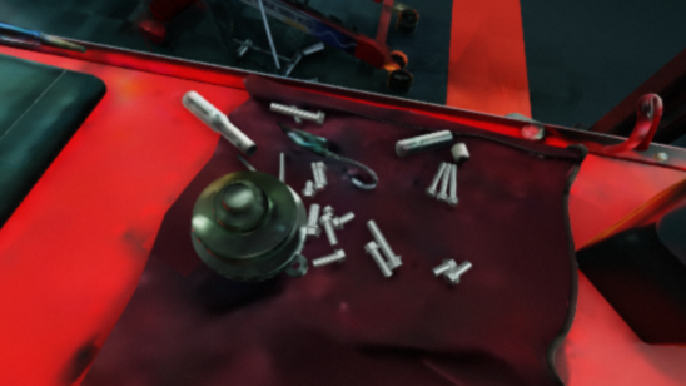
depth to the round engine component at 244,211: 6 inches
